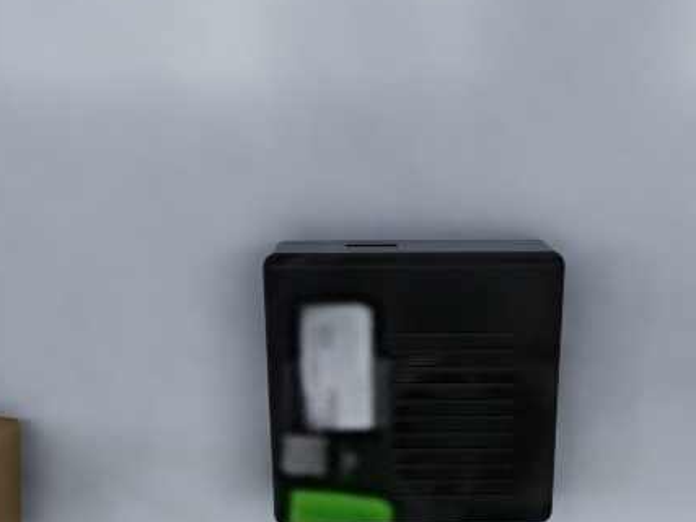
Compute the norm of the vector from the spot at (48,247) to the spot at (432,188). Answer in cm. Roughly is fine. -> 10
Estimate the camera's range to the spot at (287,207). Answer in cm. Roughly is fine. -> 20
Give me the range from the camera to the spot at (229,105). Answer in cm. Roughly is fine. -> 19
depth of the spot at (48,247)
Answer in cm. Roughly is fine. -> 20
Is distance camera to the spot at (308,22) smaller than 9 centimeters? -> No.
